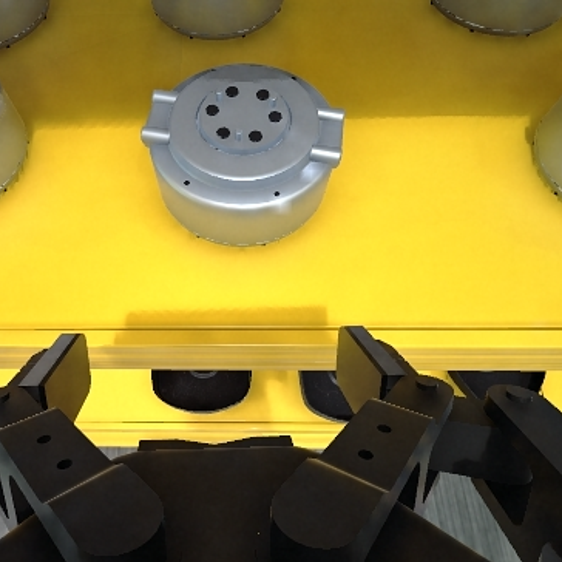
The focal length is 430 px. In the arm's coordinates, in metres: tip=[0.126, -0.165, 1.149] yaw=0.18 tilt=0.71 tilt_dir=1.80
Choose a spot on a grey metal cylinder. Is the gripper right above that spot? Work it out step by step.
Grey metal cylinder: pixel (218, 130)
Where the gripper would land: (232, 457)
Offset right in the image ≈ 0.005 m (measured in the arm's xy plane; from this camera angle, the point appears left of the landing spot)
Offset up in the image ≈ 0.105 m
Image right, in the arm's axes = (cos(yaw), sin(yaw)) = (cos(0.18), sin(0.18)) = (0.984, 0.179)
Image up, in the arm's axes = (-sin(yaw), cos(yaw)) = (-0.179, 0.984)
Move = offset right × image right + offset up × image up = 0.005 × (0.984, 0.179) + 0.105 × (-0.179, 0.984) = (-0.014, 0.104) m
New position = tip + move = (0.126, -0.165) + (-0.014, 0.104) = (0.112, -0.061) m
Length of the move = √((-0.014)² + 0.104²) = 0.105 m
Lined up (within 0.02 m)? 0.105 ≥ 0.02, so no
